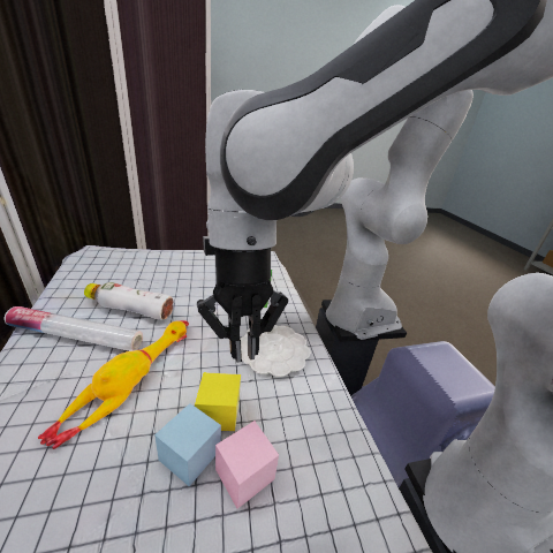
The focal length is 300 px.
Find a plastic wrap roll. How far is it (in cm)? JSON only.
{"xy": [121, 338], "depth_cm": 65.5}
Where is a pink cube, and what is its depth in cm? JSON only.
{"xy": [249, 472], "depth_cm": 42.8}
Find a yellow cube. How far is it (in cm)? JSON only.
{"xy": [218, 392], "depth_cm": 53.4}
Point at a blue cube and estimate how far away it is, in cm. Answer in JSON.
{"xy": [192, 452], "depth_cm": 44.1}
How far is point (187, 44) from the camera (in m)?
1.326
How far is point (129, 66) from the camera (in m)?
1.113
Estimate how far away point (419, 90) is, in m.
0.208
